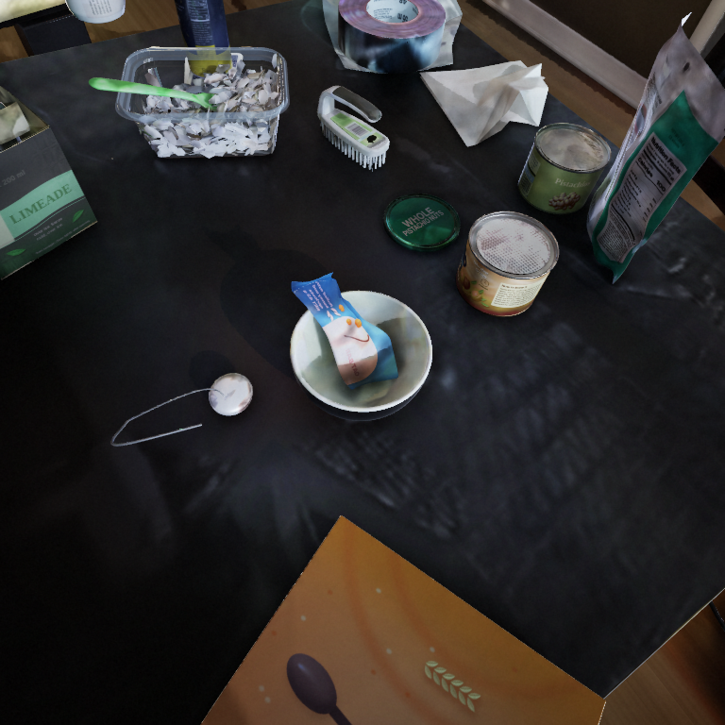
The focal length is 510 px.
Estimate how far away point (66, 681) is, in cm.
33.5
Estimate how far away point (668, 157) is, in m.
0.437
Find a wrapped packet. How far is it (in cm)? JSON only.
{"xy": [368, 347], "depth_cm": 43.2}
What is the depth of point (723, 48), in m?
0.869
